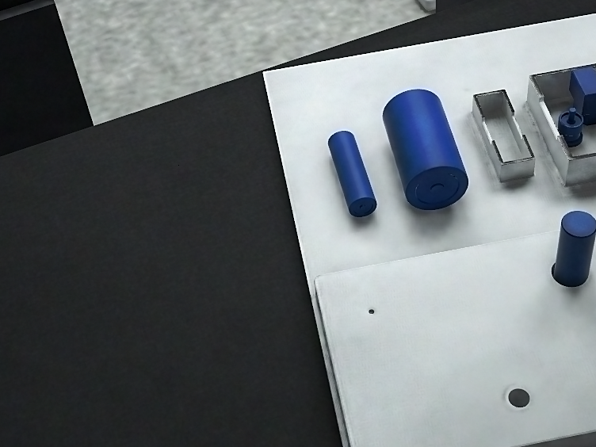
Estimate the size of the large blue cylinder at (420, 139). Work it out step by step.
True size ≈ 6.6 cm
Edges: (404, 91), (443, 207)
Apparent size = √((443 − 404)² + (207 − 91)²) = 122 px
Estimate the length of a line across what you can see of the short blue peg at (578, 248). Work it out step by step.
True size ≈ 1.5 cm
Edges: (558, 246), (592, 251)
Apparent size = √((592 − 558)² + (251 − 246)²) = 34 px
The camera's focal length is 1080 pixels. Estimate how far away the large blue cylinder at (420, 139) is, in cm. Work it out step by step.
Depth = focal length × true size / apparent size = 1080 × 6.6 / 122 = 58.4 cm
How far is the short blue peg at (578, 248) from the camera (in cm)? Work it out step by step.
Depth = focal length × true size / apparent size = 1080 × 1.5 / 34 = 47.6 cm
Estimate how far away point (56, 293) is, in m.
0.550
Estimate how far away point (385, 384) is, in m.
0.476
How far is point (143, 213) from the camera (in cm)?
58.3
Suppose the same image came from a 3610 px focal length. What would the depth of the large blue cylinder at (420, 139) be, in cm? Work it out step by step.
Depth = focal length × true size / apparent size = 3610 × 6.6 / 122 = 195.3 cm
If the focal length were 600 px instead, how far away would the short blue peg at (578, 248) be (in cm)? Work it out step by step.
Depth = focal length × true size / apparent size = 600 × 1.5 / 34 = 26.5 cm
